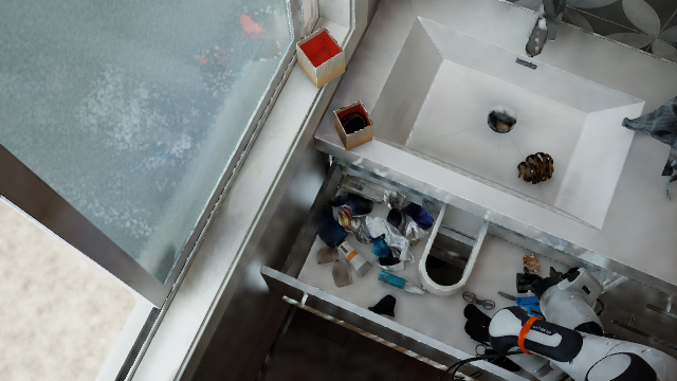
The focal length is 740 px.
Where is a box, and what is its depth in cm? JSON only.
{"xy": [324, 69], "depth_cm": 148.1}
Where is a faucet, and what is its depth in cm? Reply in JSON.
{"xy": [552, 23], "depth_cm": 155.6}
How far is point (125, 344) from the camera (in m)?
1.353
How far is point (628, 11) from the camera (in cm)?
159.9
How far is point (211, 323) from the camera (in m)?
1.404
